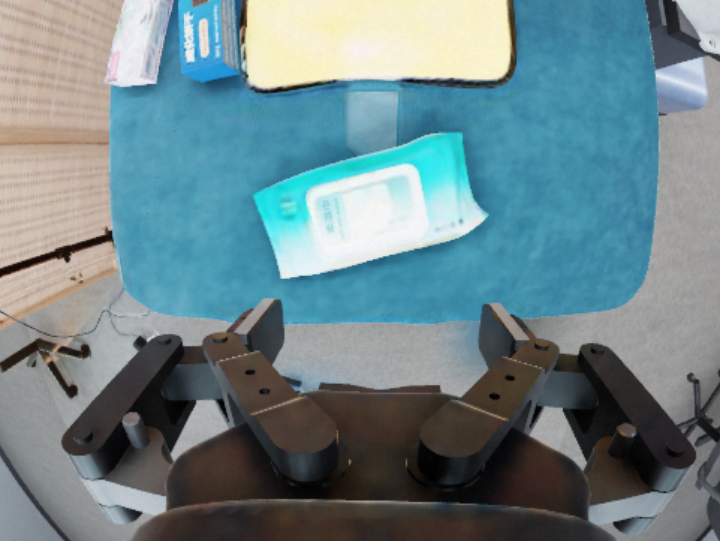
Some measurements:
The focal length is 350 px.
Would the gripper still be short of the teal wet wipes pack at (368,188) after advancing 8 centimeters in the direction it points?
Yes

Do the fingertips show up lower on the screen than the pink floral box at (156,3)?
Yes.

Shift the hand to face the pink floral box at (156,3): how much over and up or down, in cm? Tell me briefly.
25.7 centimeters left and 27.1 centimeters up, roughly.

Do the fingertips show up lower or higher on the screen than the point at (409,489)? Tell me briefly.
In the picture, the fingertips appear higher than the point at (409,489).

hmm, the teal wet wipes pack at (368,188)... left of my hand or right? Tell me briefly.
Should be left.

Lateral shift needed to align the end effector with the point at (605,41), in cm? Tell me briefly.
26.9 centimeters right, more or less.

